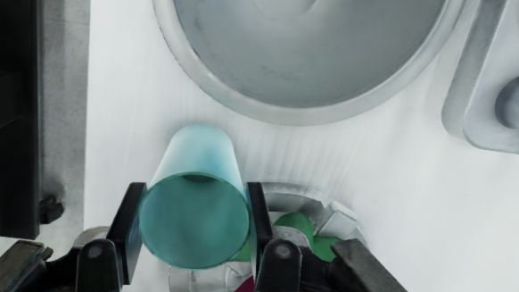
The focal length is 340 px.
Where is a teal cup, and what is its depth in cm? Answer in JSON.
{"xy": [183, 194], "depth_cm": 18.9}
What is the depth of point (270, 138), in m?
0.199
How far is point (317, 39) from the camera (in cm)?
23.3
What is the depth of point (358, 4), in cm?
22.2
